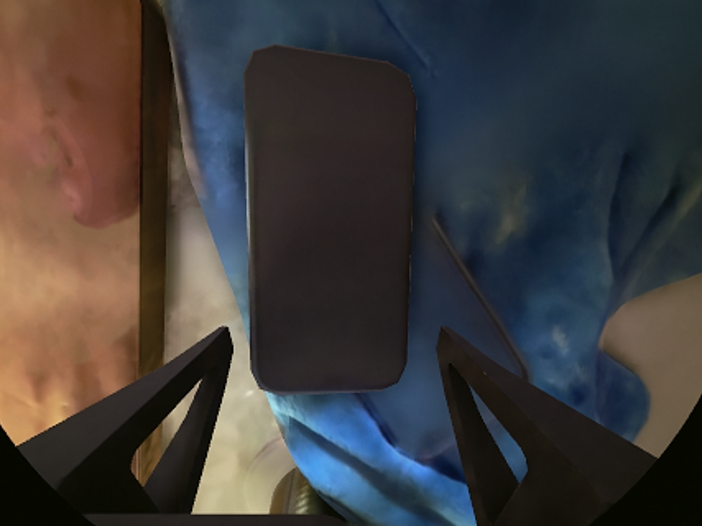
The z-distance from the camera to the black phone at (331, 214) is 14.1 cm.
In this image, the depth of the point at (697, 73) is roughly 15.1 cm.
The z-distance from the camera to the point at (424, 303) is 16.1 cm.
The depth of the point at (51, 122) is 13.5 cm.
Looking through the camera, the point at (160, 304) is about 17.1 cm away.
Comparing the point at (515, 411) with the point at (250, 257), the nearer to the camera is the point at (515, 411).
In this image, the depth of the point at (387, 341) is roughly 15.2 cm.
